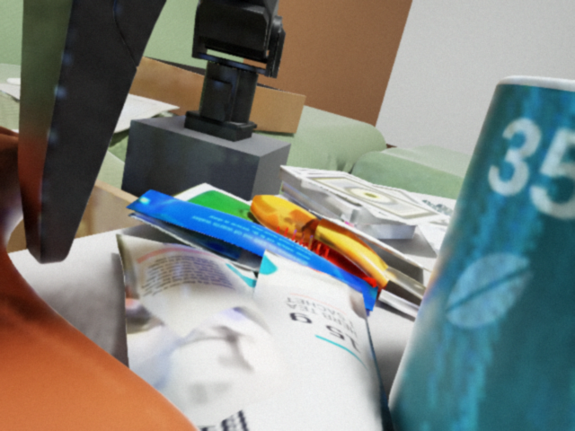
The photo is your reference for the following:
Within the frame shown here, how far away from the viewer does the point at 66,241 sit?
0.077m

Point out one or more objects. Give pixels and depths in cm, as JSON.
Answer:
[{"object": "blue stick sachet", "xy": [149, 206], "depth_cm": 20.2}, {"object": "playing card", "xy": [340, 188], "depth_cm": 29.6}, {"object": "white packaging", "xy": [197, 303], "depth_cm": 11.6}]

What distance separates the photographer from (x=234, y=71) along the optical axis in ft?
1.573

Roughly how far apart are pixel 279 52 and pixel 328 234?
0.332 metres

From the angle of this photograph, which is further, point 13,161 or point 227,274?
point 227,274

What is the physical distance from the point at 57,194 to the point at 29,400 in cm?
4.0

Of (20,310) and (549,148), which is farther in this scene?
(549,148)

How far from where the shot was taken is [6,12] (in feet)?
3.629

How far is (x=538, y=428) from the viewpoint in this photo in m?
0.084

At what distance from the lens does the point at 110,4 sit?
2.64 inches

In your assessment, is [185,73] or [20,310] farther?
[185,73]

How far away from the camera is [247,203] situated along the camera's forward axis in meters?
0.268

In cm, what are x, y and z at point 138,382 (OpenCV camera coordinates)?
(-1.5, 1.7, 4.6)

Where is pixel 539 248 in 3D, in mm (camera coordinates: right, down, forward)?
(45, 6, 84)

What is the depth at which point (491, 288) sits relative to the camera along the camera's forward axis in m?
0.092

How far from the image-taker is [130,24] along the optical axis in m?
0.070

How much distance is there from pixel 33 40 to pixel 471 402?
106 mm

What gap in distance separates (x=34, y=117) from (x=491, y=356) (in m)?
0.093
